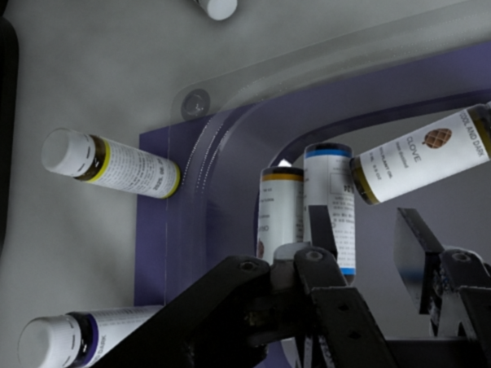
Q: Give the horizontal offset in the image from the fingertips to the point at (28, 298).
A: Left: 8.0in.
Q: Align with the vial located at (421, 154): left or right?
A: Right.
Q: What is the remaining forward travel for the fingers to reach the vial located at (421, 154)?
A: Around 0.8in.
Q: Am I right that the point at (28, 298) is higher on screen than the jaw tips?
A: No.
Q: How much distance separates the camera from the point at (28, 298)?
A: Around 12.0in.
